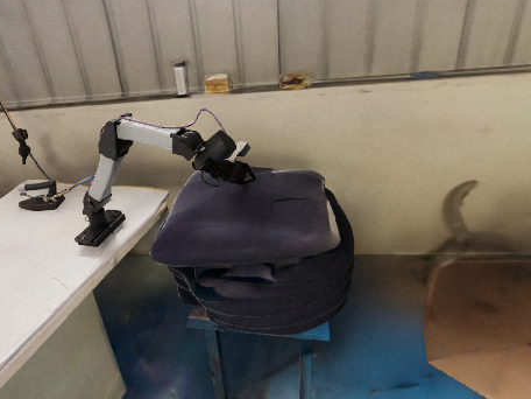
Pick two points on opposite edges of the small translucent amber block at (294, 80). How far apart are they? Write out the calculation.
Actual span ≈ 13.7 cm
Endpoints: (279, 80), (306, 80)
Span in the image = 306 − 279 = 27 px
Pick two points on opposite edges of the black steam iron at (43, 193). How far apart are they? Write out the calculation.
Actual span ≈ 12.6 cm
Endpoints: (42, 182), (46, 211)
Span in the image = √((46 − 42)² + (211 − 182)²) = 29 px
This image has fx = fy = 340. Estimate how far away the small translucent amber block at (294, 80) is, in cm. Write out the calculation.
Depth = focal length × actual span / span in the image = 340 × 13.7 / 27 = 172.5 cm
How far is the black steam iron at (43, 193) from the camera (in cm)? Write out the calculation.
Depth = focal length × actual span / span in the image = 340 × 12.6 / 29 = 147.7 cm
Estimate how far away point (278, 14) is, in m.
1.690
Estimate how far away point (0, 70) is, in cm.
194.2
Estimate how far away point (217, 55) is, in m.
1.795
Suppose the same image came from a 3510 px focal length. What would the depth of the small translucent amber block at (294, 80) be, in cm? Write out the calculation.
Depth = focal length × actual span / span in the image = 3510 × 13.7 / 27 = 1781.0 cm
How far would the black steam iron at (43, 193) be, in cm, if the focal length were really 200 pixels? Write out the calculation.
Depth = focal length × actual span / span in the image = 200 × 12.6 / 29 = 86.9 cm
